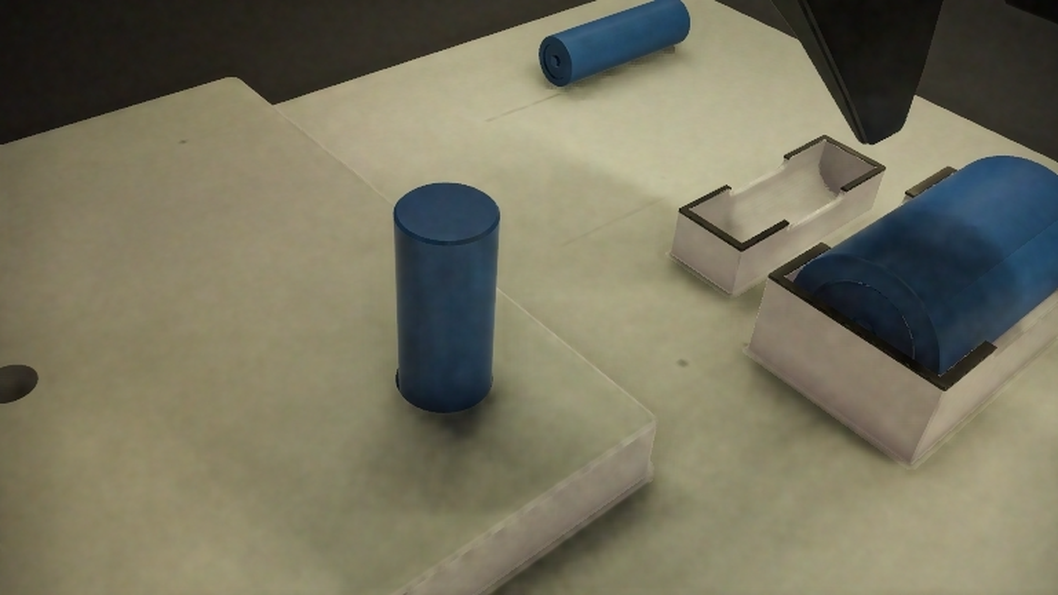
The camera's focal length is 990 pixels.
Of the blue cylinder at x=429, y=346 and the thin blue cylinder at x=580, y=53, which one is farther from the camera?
That would be the thin blue cylinder.

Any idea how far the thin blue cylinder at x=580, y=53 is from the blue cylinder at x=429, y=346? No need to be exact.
About 14 cm.

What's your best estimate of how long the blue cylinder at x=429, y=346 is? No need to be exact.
Approximately 4 cm.

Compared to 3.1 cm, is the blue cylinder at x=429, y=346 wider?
No

